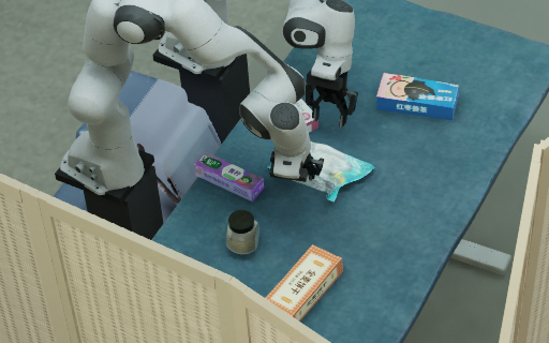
Of the point at <158, 274> and the purple toothpaste box seen at <212, 169>, which one is farther from the camera?
(A) the point at <158, 274>
(B) the purple toothpaste box seen at <212, 169>
Answer: B
Going by depth from the camera, is the point at <18, 214> the nearer one relative to the clear jar seen at <242, 247>?
(A) Yes
(B) No
Answer: A
How far does the point at <295, 308> lie from the point of view of this shot?
(A) 186 cm
(B) 412 cm
(C) 277 cm
(D) 613 cm
Answer: B
Quick sanity check: the orange biscuit box seen at <315, 266> more than 200 cm out from the camera?
(A) No
(B) Yes
Answer: B
Which object lies further away from the lens, the blue box seen at <416, 90> or the point at <90, 261>?
(A) the point at <90, 261>
(B) the blue box seen at <416, 90>
Answer: B
Which one is less deep in the scene, the point at <146, 19> or the point at <114, 214>?
(A) the point at <146, 19>
(B) the point at <114, 214>
Answer: A
Tell me the distance from the viewpoint to the point at <202, 342>.
(A) 324 cm
(B) 110 cm
(C) 557 cm
(D) 188 cm
Answer: A
